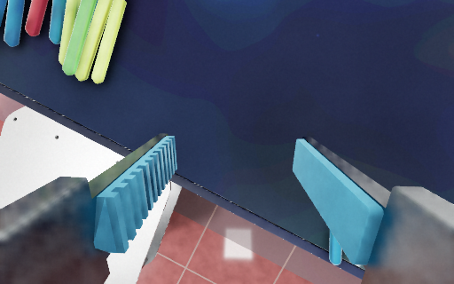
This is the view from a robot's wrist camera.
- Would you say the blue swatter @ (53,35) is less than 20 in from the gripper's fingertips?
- yes
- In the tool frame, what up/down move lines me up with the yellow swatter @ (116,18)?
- up by 3.7 in
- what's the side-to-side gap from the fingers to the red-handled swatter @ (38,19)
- left by 8.7 in
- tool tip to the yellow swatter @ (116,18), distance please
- 8.7 in
